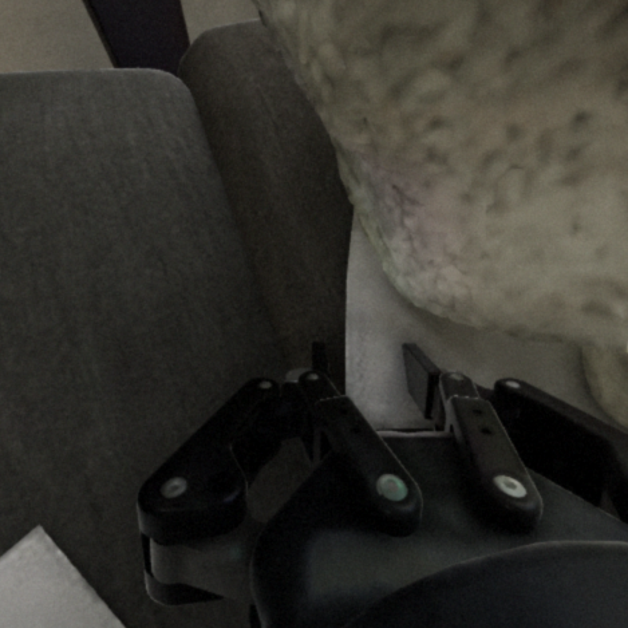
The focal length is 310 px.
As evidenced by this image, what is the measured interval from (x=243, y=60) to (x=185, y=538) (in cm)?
27.8

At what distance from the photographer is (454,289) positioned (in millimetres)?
120

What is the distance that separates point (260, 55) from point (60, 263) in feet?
0.66

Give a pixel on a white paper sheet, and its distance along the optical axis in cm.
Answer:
(36, 595), 14.1 cm

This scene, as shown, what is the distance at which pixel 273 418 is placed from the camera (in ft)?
0.38

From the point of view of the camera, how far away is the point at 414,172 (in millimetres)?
97

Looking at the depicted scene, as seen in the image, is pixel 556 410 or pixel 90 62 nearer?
pixel 556 410

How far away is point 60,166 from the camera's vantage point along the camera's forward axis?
164 millimetres

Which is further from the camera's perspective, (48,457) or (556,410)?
(48,457)

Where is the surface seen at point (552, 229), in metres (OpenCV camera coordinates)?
(0.072, -0.027, 0.092)

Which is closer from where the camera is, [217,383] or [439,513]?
[439,513]

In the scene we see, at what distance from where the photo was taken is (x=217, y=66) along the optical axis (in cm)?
21.2

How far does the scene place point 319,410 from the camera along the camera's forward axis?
0.10m

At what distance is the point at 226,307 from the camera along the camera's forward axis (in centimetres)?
18.4

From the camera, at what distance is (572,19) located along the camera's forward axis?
0.06 m

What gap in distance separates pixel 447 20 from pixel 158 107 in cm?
20.7

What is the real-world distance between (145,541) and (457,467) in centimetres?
7.6

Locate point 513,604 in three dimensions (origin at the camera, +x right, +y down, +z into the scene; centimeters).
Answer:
(1.9, 2.7, 3.2)
